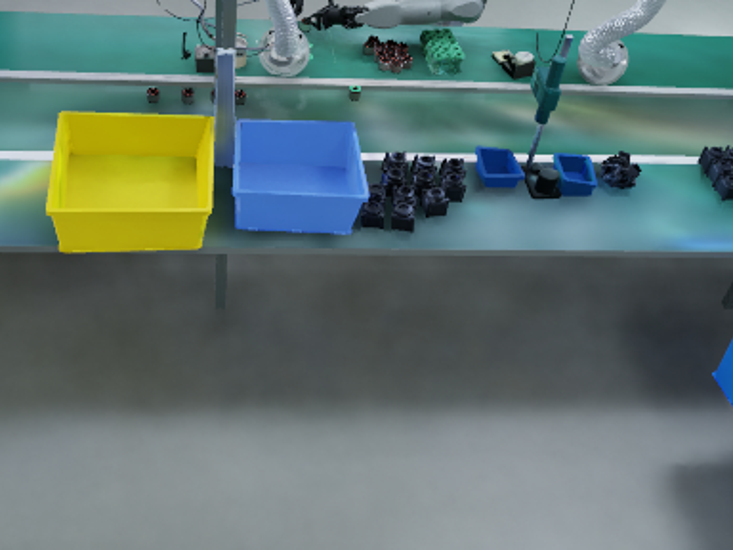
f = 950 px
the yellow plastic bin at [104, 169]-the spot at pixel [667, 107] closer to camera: The yellow plastic bin at [104, 169].
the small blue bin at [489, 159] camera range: 3.21 m.
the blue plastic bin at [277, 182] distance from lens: 3.04 m.
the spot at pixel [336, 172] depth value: 3.11 m.
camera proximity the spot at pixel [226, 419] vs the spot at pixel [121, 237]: The spot at pixel [121, 237].
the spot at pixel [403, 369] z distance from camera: 3.52 m.
